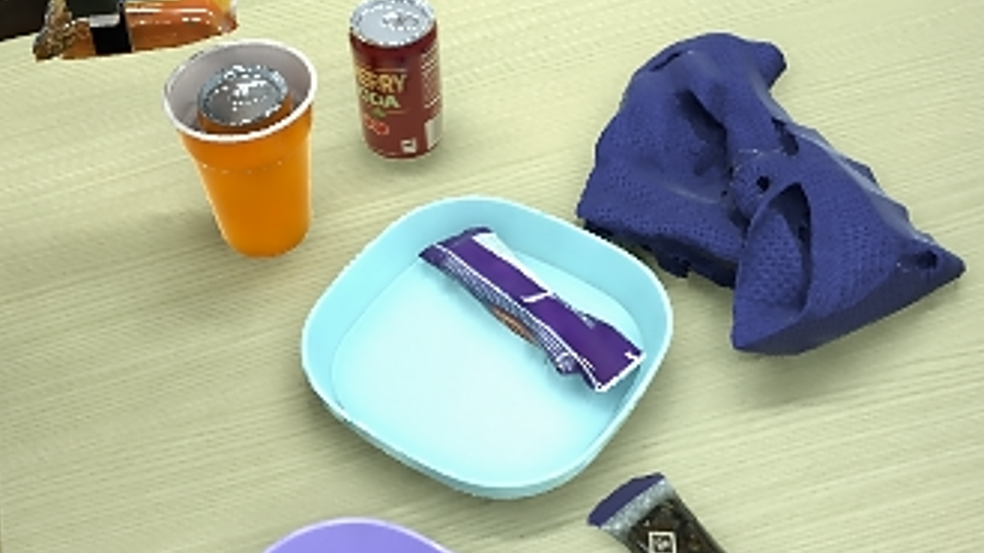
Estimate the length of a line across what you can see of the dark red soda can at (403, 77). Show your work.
Actual span ≈ 5.7 cm
Edge pixels: (353, 81), (442, 74)
Apparent span = √((442 − 353)² + (81 − 74)²) = 89 px
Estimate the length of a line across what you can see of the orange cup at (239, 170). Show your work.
Actual span ≈ 13.5 cm
Edge pixels: (239, 38), (239, 253)
Apparent span = 253 − 38 = 215 px
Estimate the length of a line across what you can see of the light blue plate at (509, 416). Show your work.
Actual span ≈ 18.7 cm
Edge pixels: (344, 272), (630, 415)
Apparent span = √((630 − 344)² + (415 − 272)²) = 320 px
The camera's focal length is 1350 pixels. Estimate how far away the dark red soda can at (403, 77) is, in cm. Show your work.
Depth = focal length × actual span / apparent span = 1350 × 5.7 / 89 = 86.5 cm
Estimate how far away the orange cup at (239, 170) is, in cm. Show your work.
Depth = focal length × actual span / apparent span = 1350 × 13.5 / 215 = 84.8 cm
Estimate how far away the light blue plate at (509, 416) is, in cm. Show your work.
Depth = focal length × actual span / apparent span = 1350 × 18.7 / 320 = 78.9 cm
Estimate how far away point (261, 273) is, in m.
0.84
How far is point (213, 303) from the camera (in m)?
0.83
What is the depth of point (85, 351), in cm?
81.4
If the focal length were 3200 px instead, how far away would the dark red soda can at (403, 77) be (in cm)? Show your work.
Depth = focal length × actual span / apparent span = 3200 × 5.7 / 89 = 204.9 cm
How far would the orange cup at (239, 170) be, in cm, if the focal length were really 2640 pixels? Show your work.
Depth = focal length × actual span / apparent span = 2640 × 13.5 / 215 = 165.8 cm
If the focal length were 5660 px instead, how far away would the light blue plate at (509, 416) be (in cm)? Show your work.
Depth = focal length × actual span / apparent span = 5660 × 18.7 / 320 = 330.8 cm
